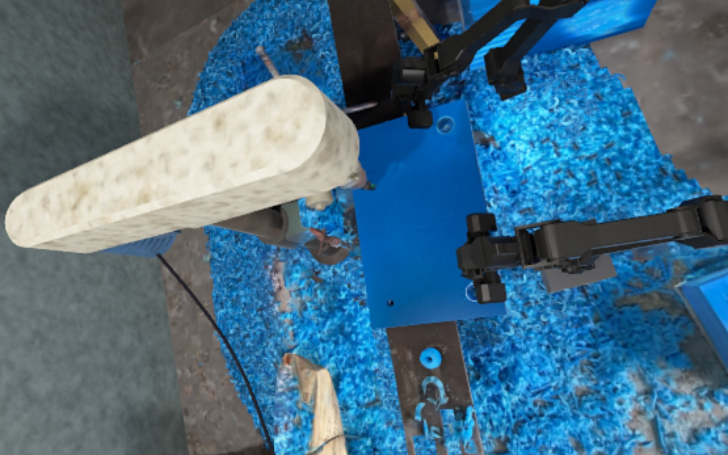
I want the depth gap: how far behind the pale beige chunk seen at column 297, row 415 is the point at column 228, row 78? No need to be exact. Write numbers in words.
Fifty-eight centimetres
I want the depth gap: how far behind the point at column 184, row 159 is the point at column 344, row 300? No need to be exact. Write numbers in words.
One hundred six centimetres
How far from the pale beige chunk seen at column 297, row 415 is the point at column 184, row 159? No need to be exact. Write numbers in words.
One hundred twenty centimetres
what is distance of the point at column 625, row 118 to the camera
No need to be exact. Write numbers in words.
One hundred sixty-five centimetres
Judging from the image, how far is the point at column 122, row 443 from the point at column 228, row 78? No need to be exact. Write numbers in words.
One hundred seventy-one centimetres
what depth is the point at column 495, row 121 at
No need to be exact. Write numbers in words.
One hundred seventy-four centimetres
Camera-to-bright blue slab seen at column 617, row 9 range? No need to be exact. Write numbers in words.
One hundred fifty-six centimetres
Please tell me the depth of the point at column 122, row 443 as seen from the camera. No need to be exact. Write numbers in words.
One hundred seventy centimetres
